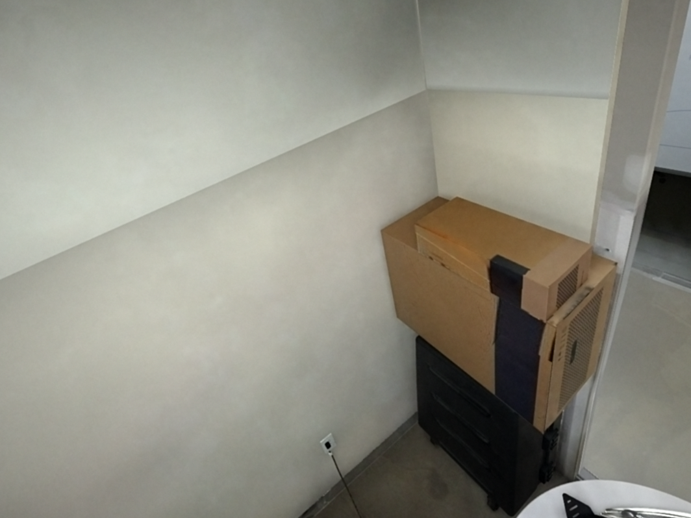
Side to side, the width of the carton at x=560, y=265 is about 0.27 m.
Of the pair the carton at x=560, y=265 and the black storage container, the one farther out is the black storage container.
